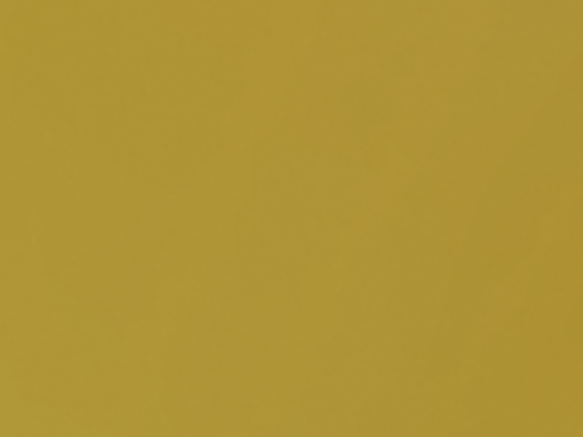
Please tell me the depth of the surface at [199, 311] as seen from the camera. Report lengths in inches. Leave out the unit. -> 23.3
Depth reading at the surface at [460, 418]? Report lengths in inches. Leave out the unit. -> 22.6
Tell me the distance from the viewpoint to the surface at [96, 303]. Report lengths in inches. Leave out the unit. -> 23.9
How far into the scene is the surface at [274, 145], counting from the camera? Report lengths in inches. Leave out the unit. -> 21.3
